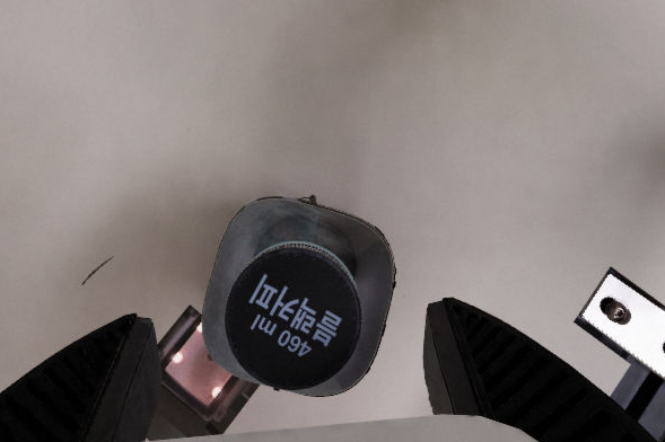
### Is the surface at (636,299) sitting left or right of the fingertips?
Right.

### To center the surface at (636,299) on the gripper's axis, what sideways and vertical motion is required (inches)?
Right: 7.7 inches, down: 3.7 inches.

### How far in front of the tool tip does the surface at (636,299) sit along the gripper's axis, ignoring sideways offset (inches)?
5.3 inches.

